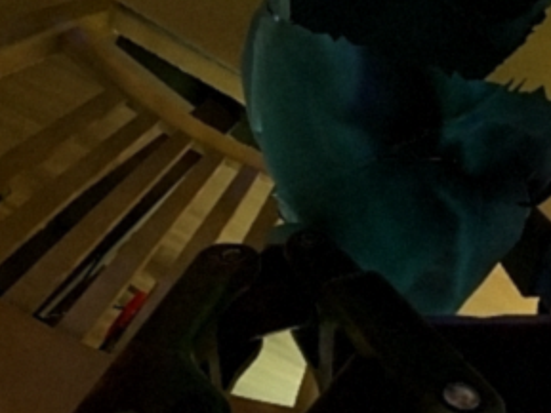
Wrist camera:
Q1. Quick check: how far is the spot at pixel (50,90) from the teal cloth at (416,29)?
A1. 1214 mm

Q2. 100 mm — is the teal cloth at (416,29) closer than that to the camera? (Y/N)
A2. N

Q3. Of the dining chair at (8,373) and the spot at pixel (286,311), which one is farther from the camera?
A3. the dining chair at (8,373)

Q4. Can you tell how much farther the camera is from the spot at pixel (50,90) than from the spot at pixel (265,244)?
A4. 1106 mm

Q5. Determine whether the spot at pixel (448,255) is positioned farther from the camera than the spot at pixel (90,313). (Y/N)
A5. N

Q6. Which is further into the scene, the spot at pixel (14,368) or the spot at pixel (107,101)?
A6. the spot at pixel (107,101)

Q7. Estimate the true distance between the dining chair at (8,373) and the spot at pixel (14,368).
A7. 4 mm

